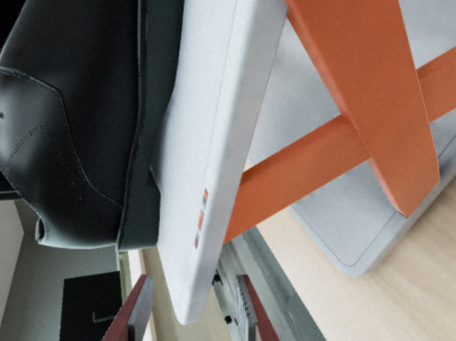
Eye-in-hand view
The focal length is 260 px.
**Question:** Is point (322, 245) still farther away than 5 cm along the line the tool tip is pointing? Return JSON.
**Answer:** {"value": true}

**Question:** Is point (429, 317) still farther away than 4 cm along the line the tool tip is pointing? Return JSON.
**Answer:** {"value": false}

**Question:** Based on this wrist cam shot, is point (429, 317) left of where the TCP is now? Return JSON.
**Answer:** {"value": false}

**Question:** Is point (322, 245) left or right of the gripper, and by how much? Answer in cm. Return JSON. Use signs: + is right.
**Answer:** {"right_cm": 12.4}

